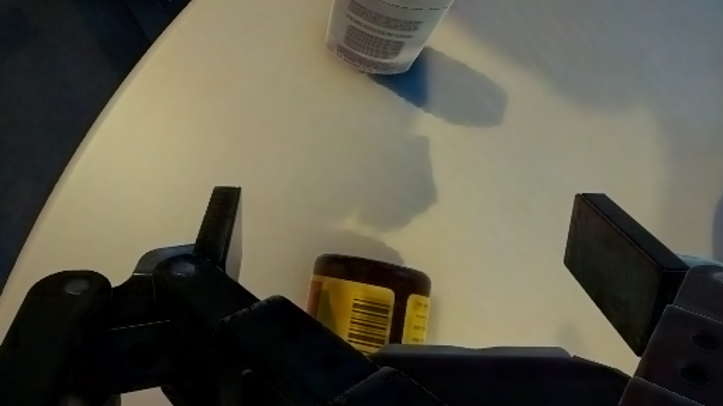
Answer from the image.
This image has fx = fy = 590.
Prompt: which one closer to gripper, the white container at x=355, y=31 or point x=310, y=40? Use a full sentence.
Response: Weighing the white container at x=355, y=31 against point x=310, y=40, the one closer to the hand is the white container at x=355, y=31.

